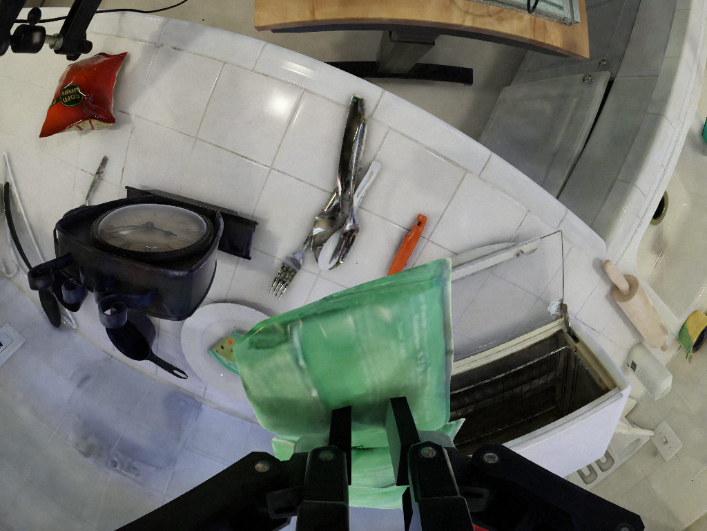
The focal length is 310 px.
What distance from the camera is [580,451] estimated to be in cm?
32.7

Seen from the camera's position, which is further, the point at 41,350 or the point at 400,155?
the point at 41,350

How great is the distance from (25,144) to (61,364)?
0.433 metres

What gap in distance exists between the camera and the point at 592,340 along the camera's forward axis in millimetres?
364

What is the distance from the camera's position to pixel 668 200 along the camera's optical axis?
554 mm

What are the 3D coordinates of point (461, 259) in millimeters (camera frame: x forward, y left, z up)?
(396, -144, 8)

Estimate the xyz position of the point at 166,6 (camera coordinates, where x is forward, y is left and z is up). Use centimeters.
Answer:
(88.0, 85.6, 118.1)

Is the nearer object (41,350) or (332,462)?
(332,462)

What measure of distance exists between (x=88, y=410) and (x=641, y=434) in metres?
1.262

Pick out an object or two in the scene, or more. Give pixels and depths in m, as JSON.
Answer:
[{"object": "white bottle", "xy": [640, 355], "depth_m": 0.476}, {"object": "black boxy appliance", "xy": [152, 277], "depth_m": 0.221}, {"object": "wooden rolling pin", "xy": [643, 319], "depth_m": 0.404}, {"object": "red snack bag", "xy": [92, 90], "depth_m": 0.249}]

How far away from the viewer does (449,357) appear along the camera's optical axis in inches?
4.93

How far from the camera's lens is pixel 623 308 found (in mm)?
416

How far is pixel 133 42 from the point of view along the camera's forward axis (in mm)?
276

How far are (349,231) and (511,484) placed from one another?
1.052 feet

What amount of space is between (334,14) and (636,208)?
599 millimetres

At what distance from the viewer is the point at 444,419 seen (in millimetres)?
133

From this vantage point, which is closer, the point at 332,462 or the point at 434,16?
the point at 332,462

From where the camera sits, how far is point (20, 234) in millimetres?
388
